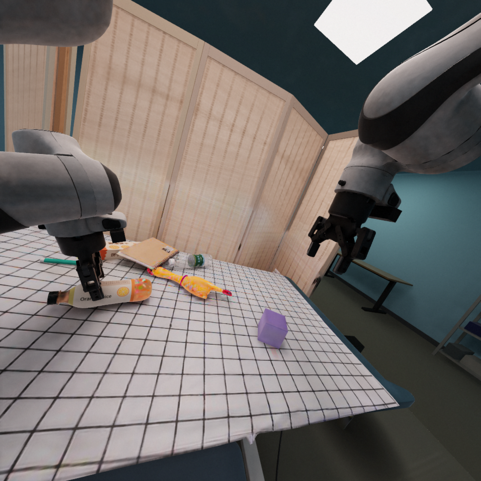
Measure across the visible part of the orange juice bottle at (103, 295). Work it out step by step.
True size ≈ 6.0 cm
Edge pixels: (102, 281), (105, 304)
Apparent size = √((105 − 102)² + (304 − 281)²) = 23 px
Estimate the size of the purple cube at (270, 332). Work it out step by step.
True size ≈ 9.9 cm
Edge pixels: (266, 343), (278, 313)
Apparent size = √((278 − 266)² + (343 − 313)²) = 32 px
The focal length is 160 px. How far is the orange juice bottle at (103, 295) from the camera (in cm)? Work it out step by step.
Distance from the camera = focal length × true size / apparent size = 160 × 6.0 / 23 = 41.7 cm
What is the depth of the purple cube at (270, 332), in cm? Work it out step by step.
Distance from the camera = focal length × true size / apparent size = 160 × 9.9 / 32 = 49.5 cm
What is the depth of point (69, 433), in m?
0.229
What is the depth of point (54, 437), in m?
0.222
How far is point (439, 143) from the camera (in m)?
0.208
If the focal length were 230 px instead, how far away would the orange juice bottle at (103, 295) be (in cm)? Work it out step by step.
Distance from the camera = focal length × true size / apparent size = 230 × 6.0 / 23 = 60.0 cm
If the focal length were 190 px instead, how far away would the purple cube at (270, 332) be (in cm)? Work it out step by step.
Distance from the camera = focal length × true size / apparent size = 190 × 9.9 / 32 = 58.8 cm
